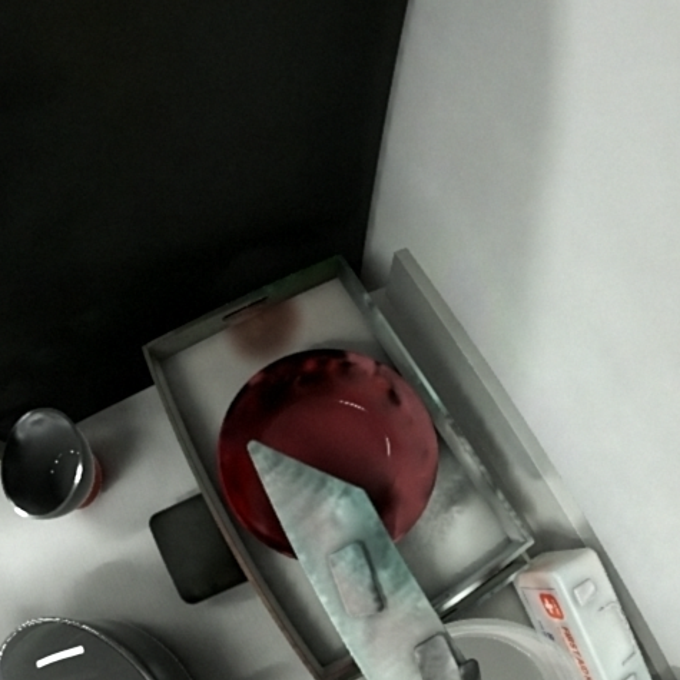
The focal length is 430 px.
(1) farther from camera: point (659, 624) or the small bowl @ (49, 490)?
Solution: The small bowl @ (49, 490).
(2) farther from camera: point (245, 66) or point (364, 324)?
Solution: Point (364, 324).
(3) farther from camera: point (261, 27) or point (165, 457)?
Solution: Point (165, 457).
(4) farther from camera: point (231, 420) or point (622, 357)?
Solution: Point (231, 420).
